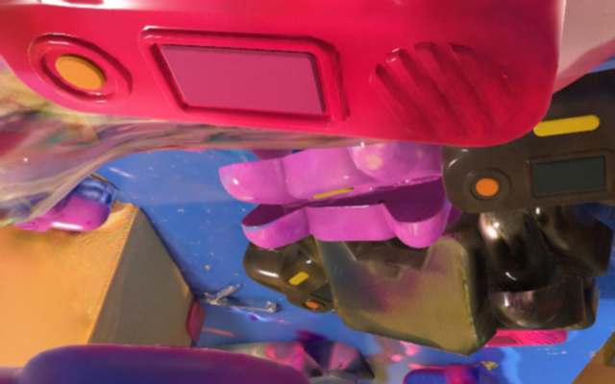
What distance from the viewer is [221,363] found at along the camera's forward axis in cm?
7.7

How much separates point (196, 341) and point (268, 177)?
0.393 metres

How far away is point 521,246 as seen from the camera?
0.361m

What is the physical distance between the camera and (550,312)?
1.216ft

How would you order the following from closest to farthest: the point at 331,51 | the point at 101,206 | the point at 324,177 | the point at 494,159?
1. the point at 331,51
2. the point at 494,159
3. the point at 324,177
4. the point at 101,206

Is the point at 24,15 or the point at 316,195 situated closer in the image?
the point at 24,15

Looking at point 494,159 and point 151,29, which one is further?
point 494,159

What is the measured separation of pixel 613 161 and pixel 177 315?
0.465 metres

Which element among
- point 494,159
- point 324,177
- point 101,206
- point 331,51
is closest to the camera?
point 331,51

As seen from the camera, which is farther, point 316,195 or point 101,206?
point 101,206

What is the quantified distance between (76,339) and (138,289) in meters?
0.081

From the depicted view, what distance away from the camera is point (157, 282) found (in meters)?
0.606

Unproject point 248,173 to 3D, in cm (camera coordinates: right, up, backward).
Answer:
(-3.2, 1.0, -37.5)

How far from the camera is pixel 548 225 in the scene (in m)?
0.362

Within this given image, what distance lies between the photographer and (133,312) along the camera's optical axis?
56.6cm

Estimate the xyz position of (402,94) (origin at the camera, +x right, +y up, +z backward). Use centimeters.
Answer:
(1.7, 1.7, -12.3)

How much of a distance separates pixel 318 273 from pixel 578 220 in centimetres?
17.8

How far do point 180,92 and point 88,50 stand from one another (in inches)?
0.74

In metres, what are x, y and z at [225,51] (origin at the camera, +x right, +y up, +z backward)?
(-0.014, 0.025, -0.123)

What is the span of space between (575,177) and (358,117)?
0.201m

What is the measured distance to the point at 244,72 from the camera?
0.126m

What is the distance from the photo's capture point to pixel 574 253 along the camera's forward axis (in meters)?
0.378

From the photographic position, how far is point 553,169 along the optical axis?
0.302 m
